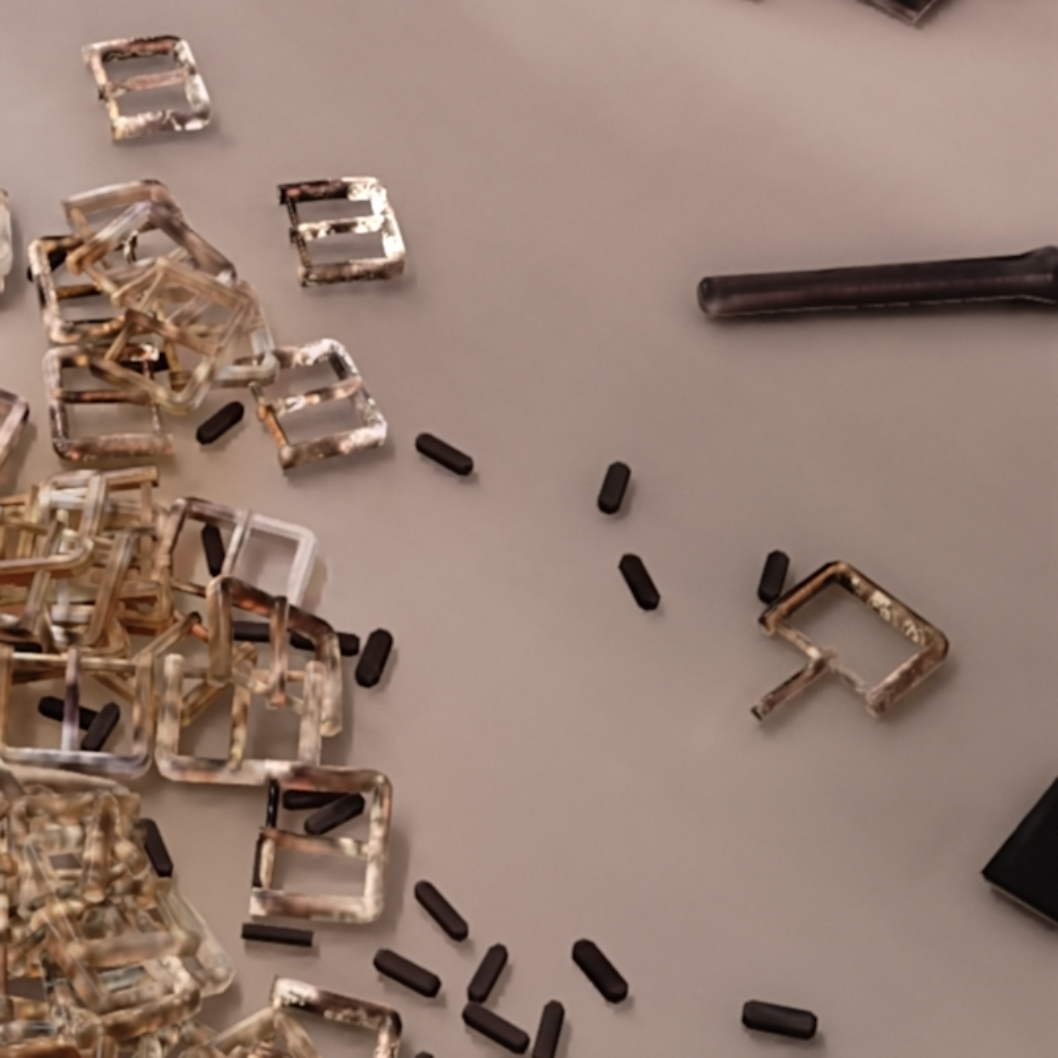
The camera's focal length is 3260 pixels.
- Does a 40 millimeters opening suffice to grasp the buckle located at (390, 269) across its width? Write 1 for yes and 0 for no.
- 1
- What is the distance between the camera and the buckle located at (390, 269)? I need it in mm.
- about 547 millimeters
